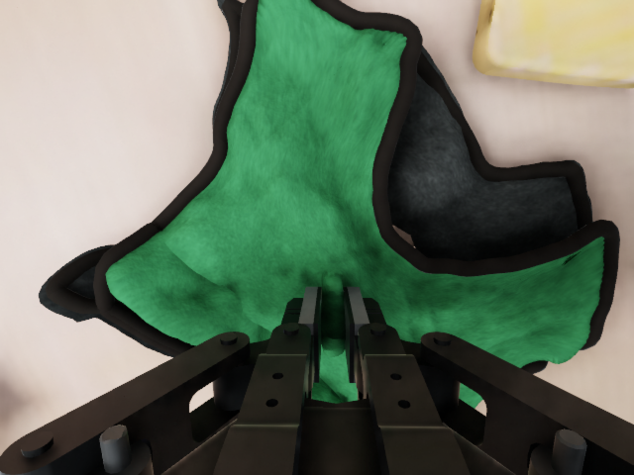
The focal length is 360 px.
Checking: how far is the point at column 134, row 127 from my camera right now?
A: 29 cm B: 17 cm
B
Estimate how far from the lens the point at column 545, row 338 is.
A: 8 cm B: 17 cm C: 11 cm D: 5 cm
B
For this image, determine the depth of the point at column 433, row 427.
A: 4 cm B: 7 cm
B
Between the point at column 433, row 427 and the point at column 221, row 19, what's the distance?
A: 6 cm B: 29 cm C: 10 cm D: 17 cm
D
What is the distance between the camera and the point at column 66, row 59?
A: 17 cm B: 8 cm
A
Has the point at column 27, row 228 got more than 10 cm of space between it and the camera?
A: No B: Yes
B
